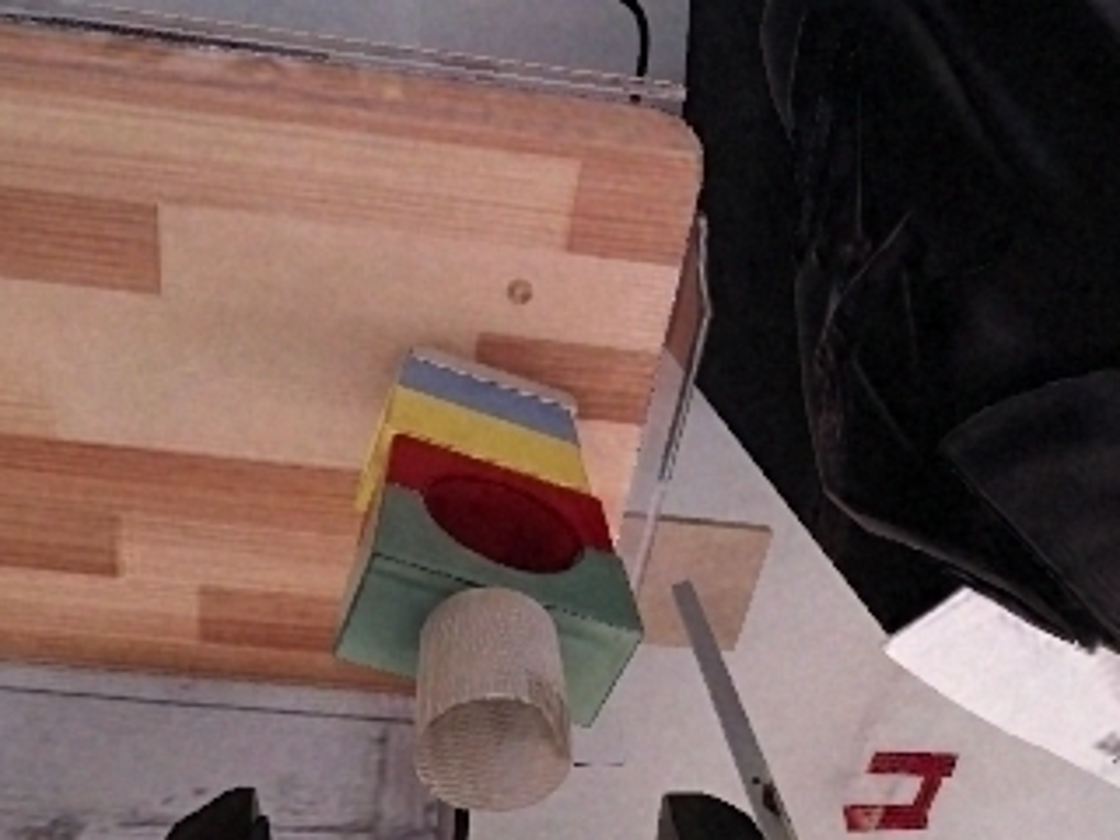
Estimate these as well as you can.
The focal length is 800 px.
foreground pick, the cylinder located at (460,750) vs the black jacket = cylinder
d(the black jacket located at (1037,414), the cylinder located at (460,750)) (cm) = 27
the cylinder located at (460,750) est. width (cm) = 3
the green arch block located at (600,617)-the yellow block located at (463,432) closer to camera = green arch block
